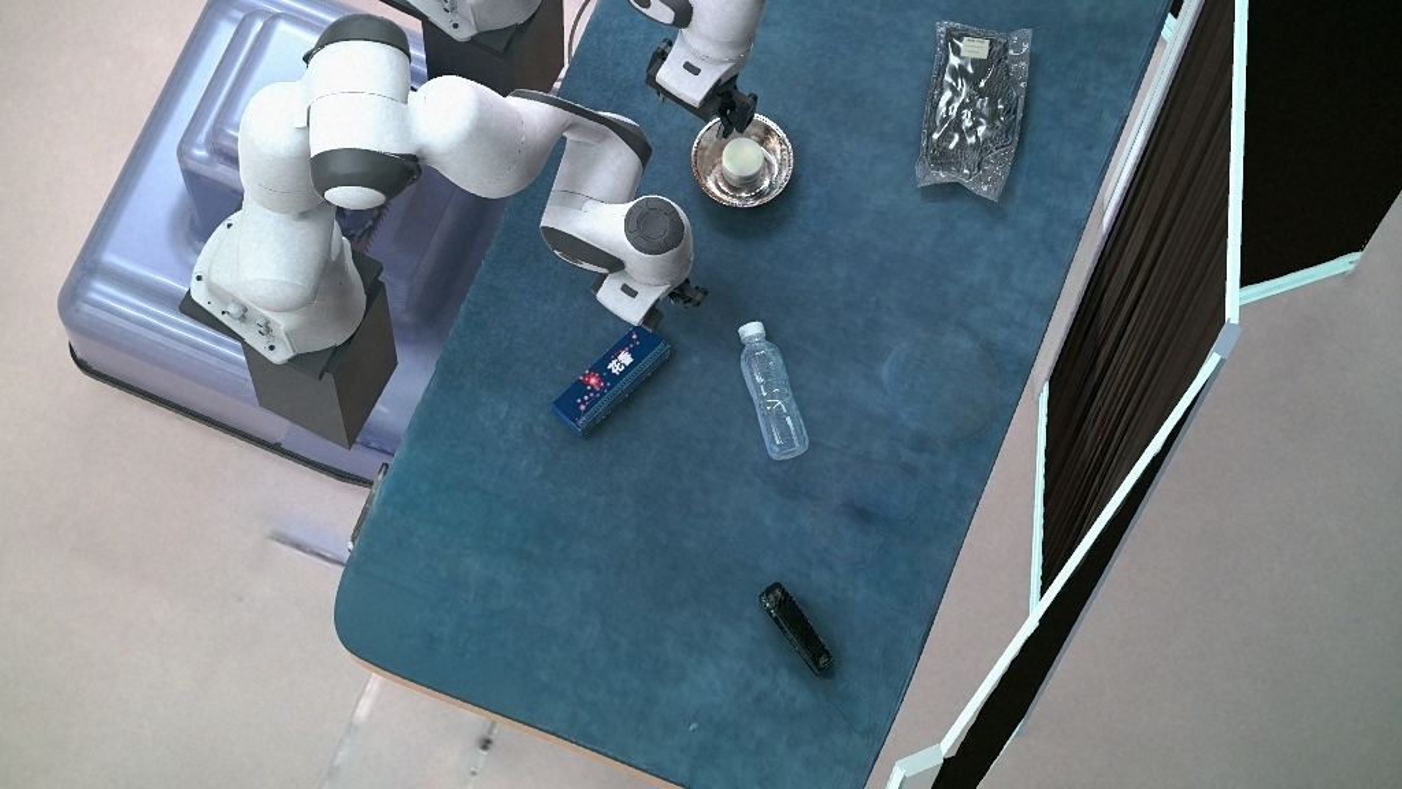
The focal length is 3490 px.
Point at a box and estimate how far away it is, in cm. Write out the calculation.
Location: (600, 402)
Edge pixels: (563, 423), (657, 334)
Apparent size = √((657 - 563)² + (423 - 334)²) = 129 px
True size ≈ 16.5 cm
Depth = focal length · true size / apparent size = 3490 · 16.5 / 129 = 446.4 cm
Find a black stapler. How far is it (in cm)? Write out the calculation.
Location: (786, 611)
Edge pixels: (767, 587), (828, 669)
Apparent size = √((828 - 767)² + (669 - 587)²) = 102 px
True size ≈ 12.6 cm
Depth = focal length · true size / apparent size = 3490 · 12.6 / 102 = 431.1 cm
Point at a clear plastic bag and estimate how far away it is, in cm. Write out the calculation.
Location: (968, 110)
Edge pixels: (927, 102), (1021, 116)
Apparent size = √((1021 - 927)² + (116 - 102)²) = 95 px
True size ≈ 12.4 cm
Depth = focal length · true size / apparent size = 3490 · 12.4 / 95 = 455.5 cm
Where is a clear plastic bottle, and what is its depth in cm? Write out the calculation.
Location: (776, 414)
Edge pixels: (753, 335), (792, 457)
Apparent size = √((792 - 753)² + (457 - 335)²) = 128 px
True size ≈ 16.3 cm
Depth = focal length · true size / apparent size = 3490 · 16.3 / 128 = 444.4 cm
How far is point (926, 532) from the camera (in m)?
4.412
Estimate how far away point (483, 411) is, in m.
4.443
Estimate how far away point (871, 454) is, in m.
4.441
